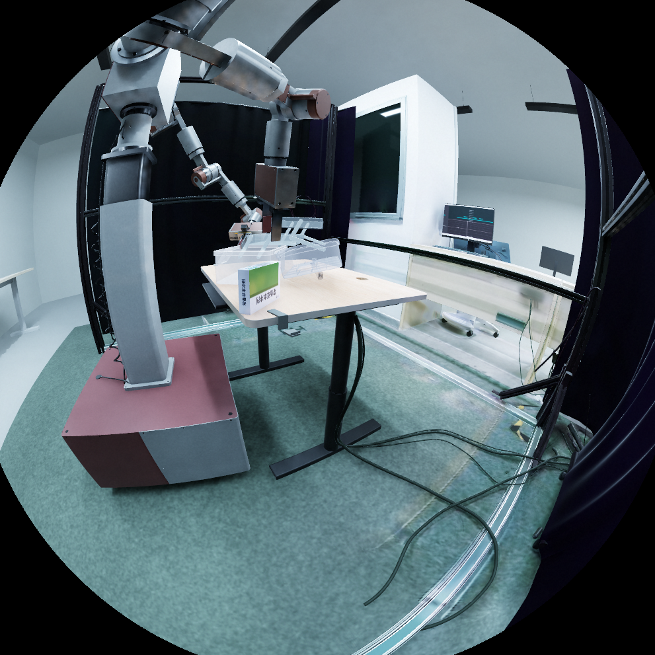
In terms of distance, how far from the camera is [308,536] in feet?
1.742

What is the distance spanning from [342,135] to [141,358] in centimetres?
230.7

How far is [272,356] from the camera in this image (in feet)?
4.957

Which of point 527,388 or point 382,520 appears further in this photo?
point 527,388

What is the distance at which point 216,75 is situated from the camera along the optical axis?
16.3 centimetres

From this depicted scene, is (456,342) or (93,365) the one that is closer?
(93,365)

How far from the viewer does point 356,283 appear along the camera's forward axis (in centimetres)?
80.9

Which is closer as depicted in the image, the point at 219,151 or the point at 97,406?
the point at 97,406

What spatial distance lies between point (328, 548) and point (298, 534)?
10.0 centimetres

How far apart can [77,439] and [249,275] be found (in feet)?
2.250

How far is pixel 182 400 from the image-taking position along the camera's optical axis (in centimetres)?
60.8

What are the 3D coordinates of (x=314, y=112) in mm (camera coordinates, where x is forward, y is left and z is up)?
(315, 22, 385)

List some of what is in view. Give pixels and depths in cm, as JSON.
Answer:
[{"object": "clear plastic storage box", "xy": [308, 263], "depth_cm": 66.1}]

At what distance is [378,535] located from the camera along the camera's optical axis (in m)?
0.536

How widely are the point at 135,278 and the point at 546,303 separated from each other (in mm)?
1898

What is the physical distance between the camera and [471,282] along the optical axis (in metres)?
1.440

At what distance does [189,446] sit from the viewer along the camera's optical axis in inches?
21.51

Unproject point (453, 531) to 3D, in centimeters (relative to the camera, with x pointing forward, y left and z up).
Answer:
(51.2, -40.2, -65.1)
